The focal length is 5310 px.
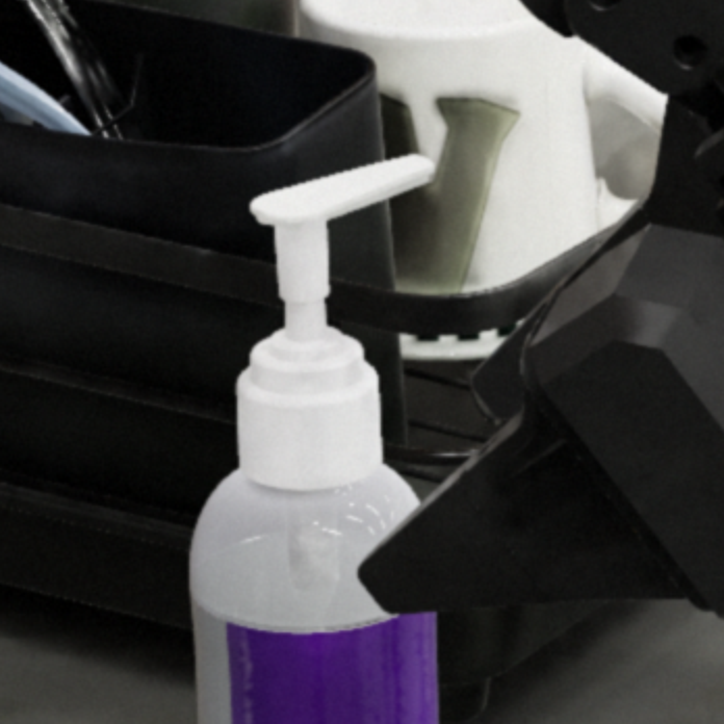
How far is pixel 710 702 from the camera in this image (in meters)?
1.277

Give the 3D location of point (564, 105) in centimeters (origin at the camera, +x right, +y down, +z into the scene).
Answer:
(5.2, -6.5, 135.2)

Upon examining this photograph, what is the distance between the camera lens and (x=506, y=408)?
3.458ft

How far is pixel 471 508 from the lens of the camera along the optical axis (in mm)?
951

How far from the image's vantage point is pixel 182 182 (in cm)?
121.7

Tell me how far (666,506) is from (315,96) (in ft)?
1.218

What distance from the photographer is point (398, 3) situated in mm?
1369

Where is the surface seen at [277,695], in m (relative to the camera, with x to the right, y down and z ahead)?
(-0.016, 0.064, 1.016)

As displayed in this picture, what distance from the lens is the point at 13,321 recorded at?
4.181 feet

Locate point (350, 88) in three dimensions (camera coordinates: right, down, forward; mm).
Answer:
(-3, -63, 1226)

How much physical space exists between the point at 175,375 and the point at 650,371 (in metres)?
0.372

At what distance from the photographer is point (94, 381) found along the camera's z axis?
49.78 inches

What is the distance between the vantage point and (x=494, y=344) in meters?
1.353

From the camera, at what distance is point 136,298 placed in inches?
49.05
